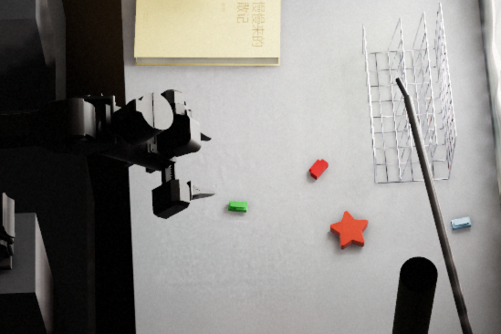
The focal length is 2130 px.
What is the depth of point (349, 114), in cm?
351.1
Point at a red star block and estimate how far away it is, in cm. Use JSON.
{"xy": [355, 227], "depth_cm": 341.4}
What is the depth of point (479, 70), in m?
3.533
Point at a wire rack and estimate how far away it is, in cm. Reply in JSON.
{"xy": [363, 30], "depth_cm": 345.1}
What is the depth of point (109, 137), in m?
3.013
